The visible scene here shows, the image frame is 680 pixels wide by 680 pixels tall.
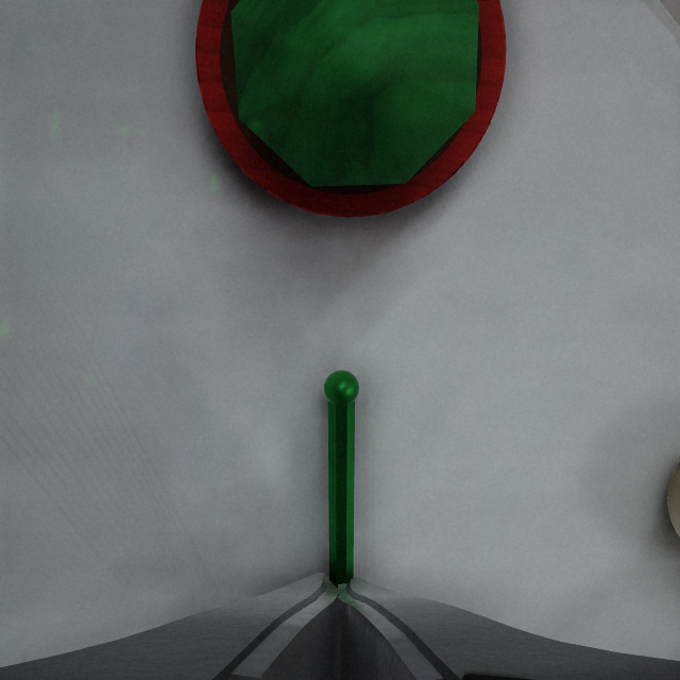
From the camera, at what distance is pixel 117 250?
4.19 inches

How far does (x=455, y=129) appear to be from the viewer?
67 mm

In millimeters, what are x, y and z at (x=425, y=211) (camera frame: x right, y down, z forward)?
(13, -19, 105)

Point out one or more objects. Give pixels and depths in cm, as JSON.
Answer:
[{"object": "pole", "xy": [340, 547], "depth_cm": 11.5}]

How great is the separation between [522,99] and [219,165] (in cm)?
4.3

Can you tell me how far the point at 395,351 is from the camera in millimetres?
112

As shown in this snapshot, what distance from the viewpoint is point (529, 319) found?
0.363ft

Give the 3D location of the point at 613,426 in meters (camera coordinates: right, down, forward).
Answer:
(0.045, 0.014, 0.117)

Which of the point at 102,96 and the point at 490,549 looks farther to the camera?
the point at 490,549

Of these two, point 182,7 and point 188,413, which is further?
point 188,413

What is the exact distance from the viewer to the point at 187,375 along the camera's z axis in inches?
4.48

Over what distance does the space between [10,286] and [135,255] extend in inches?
0.79

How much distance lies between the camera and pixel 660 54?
97 millimetres

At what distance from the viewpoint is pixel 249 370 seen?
11.4cm

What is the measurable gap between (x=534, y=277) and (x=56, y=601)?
10.1cm

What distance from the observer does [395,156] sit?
2.57 inches

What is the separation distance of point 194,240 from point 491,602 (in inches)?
3.27
